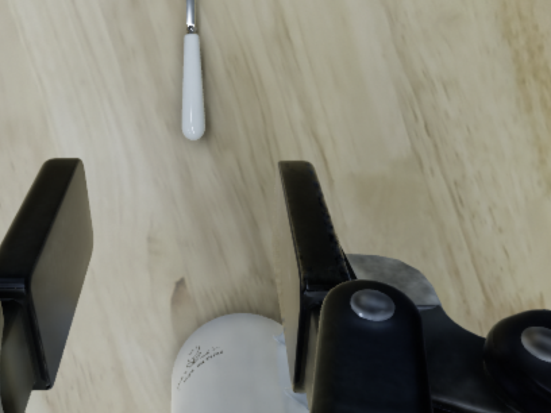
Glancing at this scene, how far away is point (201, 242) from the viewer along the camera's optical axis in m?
0.347

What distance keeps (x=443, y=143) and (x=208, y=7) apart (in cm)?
16.1

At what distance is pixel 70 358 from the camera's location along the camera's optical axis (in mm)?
345

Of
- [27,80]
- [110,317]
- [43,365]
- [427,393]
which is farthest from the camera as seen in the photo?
[110,317]

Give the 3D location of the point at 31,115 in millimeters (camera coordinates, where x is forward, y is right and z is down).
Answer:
(327, -143, -53)

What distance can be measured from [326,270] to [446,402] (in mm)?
21

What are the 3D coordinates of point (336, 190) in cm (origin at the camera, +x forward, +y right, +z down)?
(35.4, 3.6, -1.0)

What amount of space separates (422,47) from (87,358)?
0.272 meters

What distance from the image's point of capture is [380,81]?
1.147 ft

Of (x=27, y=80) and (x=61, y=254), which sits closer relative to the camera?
(x=61, y=254)

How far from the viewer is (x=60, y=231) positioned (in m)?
0.091

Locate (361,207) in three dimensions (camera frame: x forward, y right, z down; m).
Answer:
(0.356, 0.051, 0.000)

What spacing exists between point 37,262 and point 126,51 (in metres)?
0.274

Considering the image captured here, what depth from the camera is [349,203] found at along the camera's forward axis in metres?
0.355

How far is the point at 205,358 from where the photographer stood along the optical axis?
0.997 ft

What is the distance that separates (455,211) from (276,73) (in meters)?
0.136

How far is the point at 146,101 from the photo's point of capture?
0.334m

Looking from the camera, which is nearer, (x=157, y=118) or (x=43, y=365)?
(x=43, y=365)

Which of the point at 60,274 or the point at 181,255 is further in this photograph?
the point at 181,255

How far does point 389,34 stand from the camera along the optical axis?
1.139ft

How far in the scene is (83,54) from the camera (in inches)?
12.87

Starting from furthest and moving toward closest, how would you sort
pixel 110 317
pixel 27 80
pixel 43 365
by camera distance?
pixel 110 317, pixel 27 80, pixel 43 365

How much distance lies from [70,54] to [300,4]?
13.8cm
